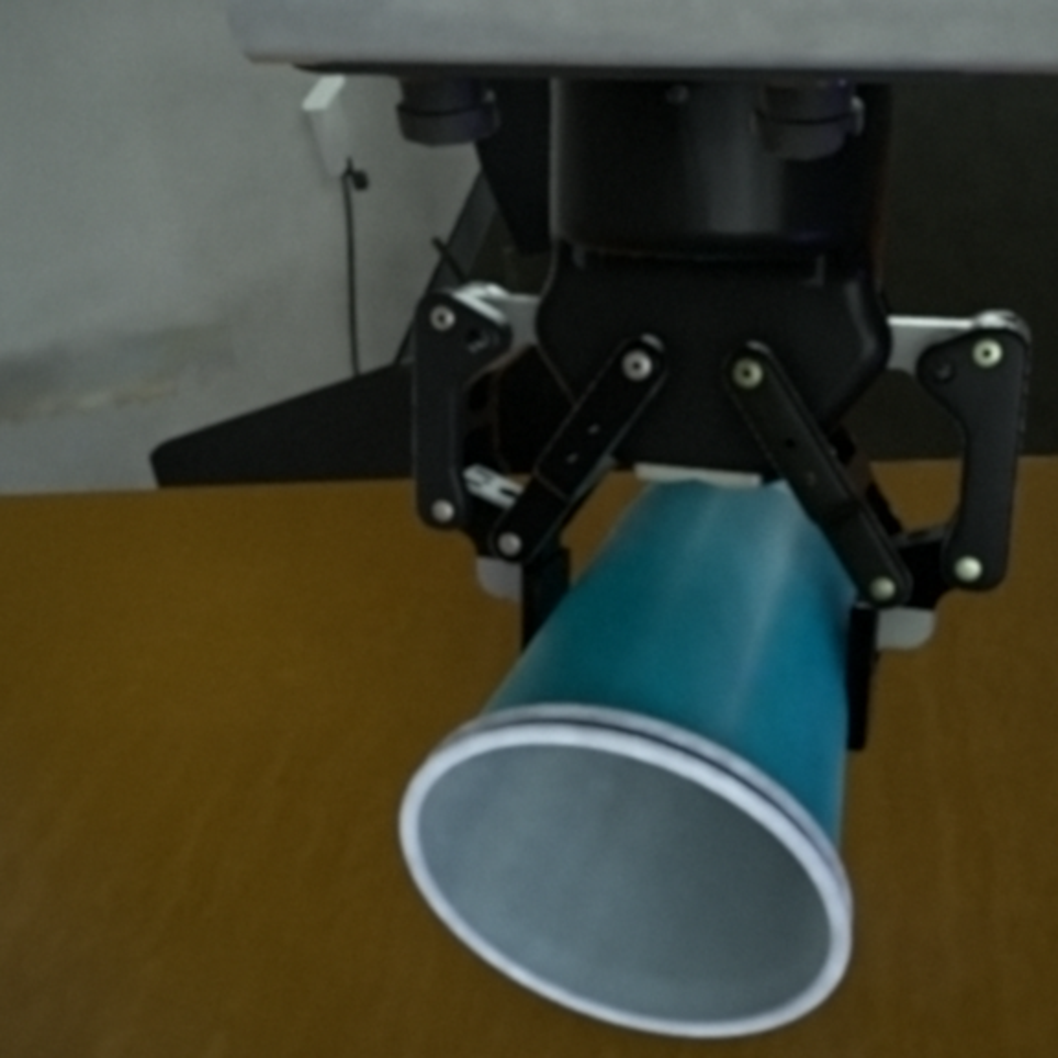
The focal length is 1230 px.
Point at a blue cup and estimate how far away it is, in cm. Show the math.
Position in the image: (675, 821)
Edge pixels: (624, 1024), (630, 503)
Size in the image = √((630 - 624)² + (1024 - 503)²) = 521 px
Real size ≈ 12.6 cm
Distance from the camera = focal length · real size / size in the image = 1230 · 12.6 / 521 = 29.7 cm
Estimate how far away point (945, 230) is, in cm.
212.6
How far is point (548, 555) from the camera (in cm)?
31.1
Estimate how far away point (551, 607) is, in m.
0.314
